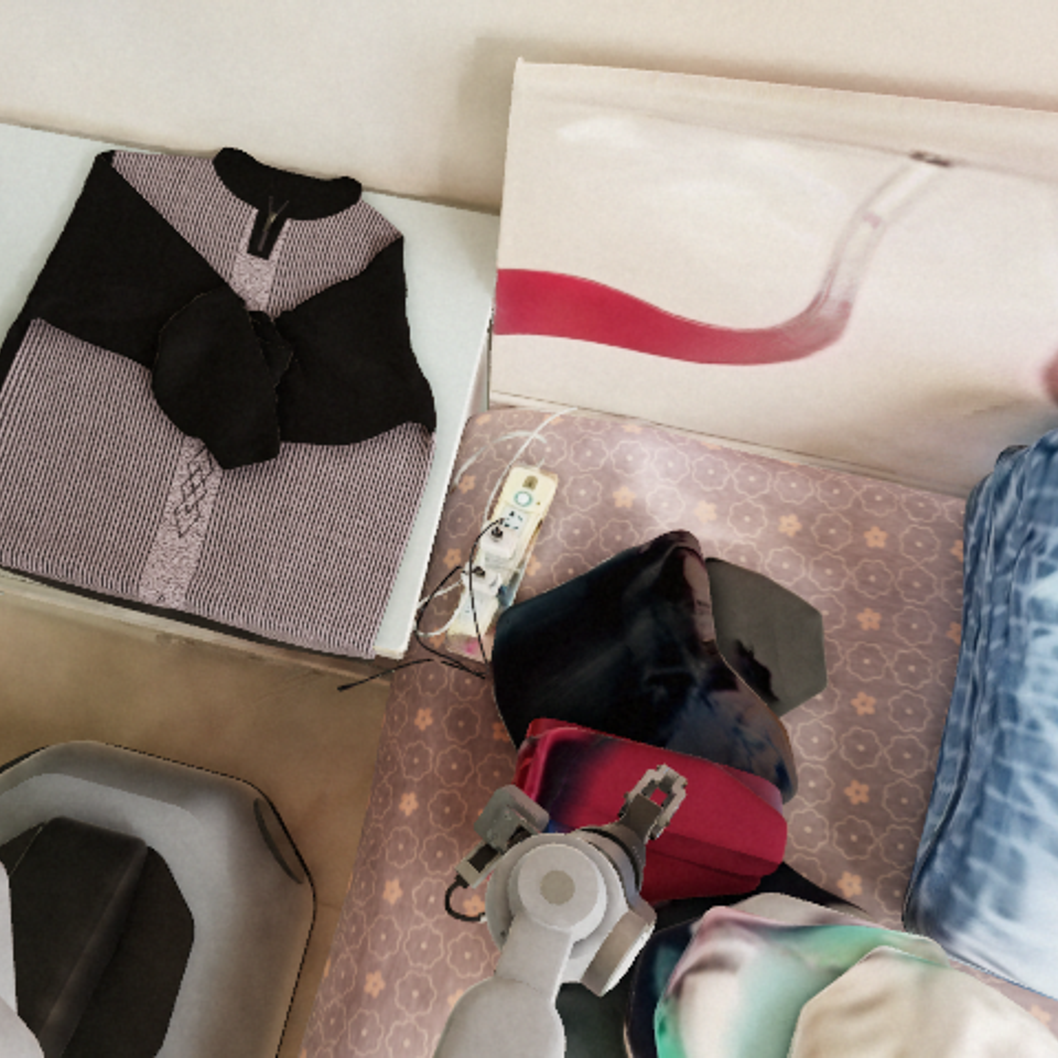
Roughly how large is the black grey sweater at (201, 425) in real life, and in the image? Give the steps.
Actual size ≈ 51.9 cm
Opposite edges: (145, 613), (278, 170)
Size in the image = √((278 − 145)² + (613 − 170)²) = 463 px
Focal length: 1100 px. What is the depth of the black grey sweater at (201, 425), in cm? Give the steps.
Depth = focal length × actual size / size in the image = 1100 × 51.9 / 463 = 123.3 cm
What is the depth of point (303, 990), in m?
1.647
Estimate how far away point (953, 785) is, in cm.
113.3
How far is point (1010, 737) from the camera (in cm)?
105.3
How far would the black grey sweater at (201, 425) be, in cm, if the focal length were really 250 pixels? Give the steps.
Depth = focal length × actual size / size in the image = 250 × 51.9 / 463 = 28.0 cm
